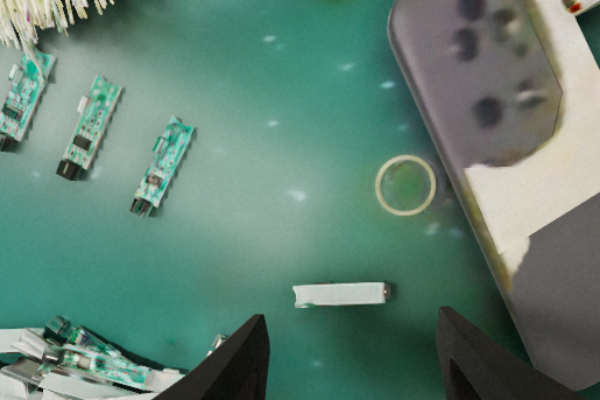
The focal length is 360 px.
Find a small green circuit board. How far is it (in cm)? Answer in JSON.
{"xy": [73, 162], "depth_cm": 12.7}
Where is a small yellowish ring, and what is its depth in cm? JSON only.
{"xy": [396, 212], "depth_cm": 13.5}
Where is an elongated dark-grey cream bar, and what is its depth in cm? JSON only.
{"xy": [463, 55], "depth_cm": 11.6}
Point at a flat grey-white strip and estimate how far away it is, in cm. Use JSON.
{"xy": [47, 372], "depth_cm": 12.8}
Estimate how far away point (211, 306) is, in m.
0.14
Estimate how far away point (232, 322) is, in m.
0.14
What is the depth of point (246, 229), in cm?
13.5
